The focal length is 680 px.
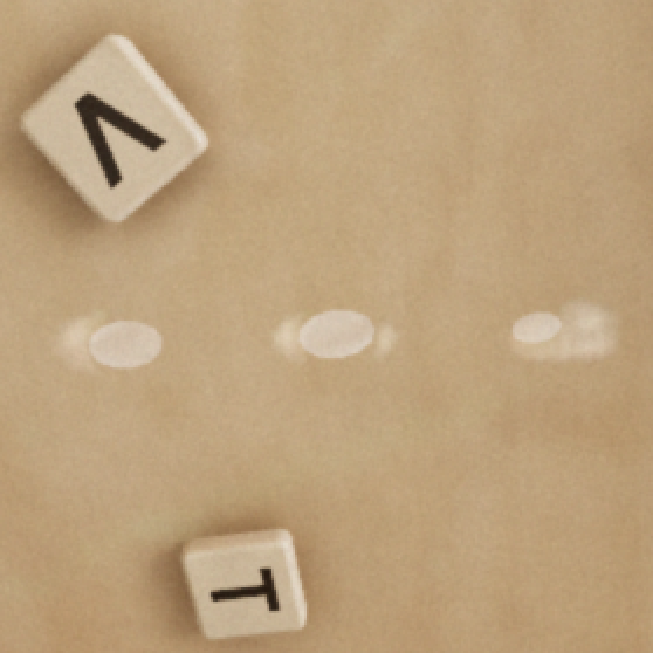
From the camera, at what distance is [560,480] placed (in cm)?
11.3

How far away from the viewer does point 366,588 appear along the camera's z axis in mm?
121

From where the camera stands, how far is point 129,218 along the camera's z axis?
100 mm

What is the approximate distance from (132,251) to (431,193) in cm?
4.5

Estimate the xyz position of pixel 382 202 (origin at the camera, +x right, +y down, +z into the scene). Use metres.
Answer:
(0.008, -0.018, 0.098)

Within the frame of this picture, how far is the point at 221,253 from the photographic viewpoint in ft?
0.332

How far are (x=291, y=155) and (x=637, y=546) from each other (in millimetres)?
88

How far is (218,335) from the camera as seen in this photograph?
0.346 ft

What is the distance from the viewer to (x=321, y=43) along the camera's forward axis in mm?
91

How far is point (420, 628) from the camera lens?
0.124m

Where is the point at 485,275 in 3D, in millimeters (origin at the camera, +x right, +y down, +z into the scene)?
(24, -8, 102)

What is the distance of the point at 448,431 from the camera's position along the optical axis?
0.363ft

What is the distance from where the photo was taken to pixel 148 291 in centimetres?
10.3

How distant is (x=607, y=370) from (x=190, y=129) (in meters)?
0.072

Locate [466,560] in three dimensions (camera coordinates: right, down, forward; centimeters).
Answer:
(2.4, 4.1, 11.9)

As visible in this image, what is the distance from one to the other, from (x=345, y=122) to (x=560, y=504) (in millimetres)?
72
